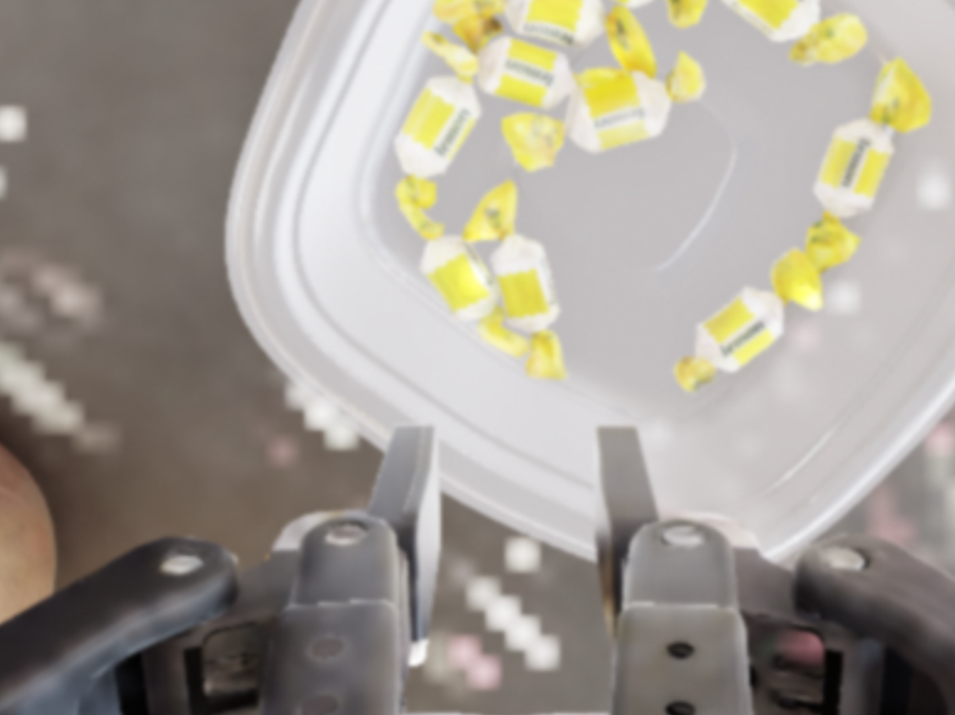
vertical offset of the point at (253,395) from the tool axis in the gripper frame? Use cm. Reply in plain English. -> It's 3.5 centimeters down in the gripper's frame.
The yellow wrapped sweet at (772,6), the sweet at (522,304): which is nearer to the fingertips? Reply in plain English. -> That would be the sweet.
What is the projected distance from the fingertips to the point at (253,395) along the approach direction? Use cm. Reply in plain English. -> About 13.4 centimeters along the axis.
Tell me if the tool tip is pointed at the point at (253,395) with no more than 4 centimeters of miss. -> no
